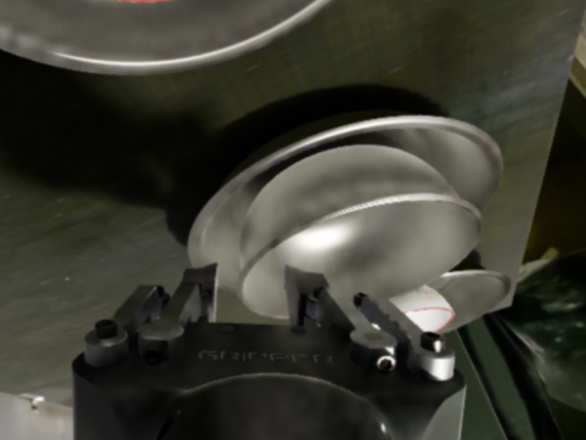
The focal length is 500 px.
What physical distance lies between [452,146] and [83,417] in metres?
0.220

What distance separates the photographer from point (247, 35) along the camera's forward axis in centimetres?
15.6

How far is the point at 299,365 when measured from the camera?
0.122 meters

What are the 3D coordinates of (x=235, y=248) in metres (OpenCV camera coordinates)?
(-0.036, 0.017, 0.302)

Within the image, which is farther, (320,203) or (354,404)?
(320,203)

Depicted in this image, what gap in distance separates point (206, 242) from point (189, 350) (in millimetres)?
144

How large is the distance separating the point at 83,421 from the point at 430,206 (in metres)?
0.223

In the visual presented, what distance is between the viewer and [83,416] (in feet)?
0.360

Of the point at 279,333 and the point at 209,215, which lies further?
the point at 209,215

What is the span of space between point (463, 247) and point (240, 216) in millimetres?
121

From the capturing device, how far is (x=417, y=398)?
0.374ft

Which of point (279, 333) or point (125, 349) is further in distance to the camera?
point (279, 333)

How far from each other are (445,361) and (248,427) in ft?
0.193

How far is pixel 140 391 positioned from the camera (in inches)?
4.13

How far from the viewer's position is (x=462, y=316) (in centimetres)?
48.5

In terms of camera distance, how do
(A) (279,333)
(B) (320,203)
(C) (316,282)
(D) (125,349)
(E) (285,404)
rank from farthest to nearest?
(B) (320,203)
(C) (316,282)
(A) (279,333)
(D) (125,349)
(E) (285,404)

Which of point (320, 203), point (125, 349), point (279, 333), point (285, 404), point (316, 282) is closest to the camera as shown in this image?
point (285, 404)

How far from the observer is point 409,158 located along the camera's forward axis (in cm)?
23.6

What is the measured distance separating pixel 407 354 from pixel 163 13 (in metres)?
0.125

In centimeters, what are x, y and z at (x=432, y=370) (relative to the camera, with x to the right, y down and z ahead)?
(3.1, 3.4, 12.0)

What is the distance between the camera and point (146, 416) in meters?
0.100

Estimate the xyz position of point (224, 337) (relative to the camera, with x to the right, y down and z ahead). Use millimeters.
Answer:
(-19, 31, 133)

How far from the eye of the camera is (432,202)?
286mm
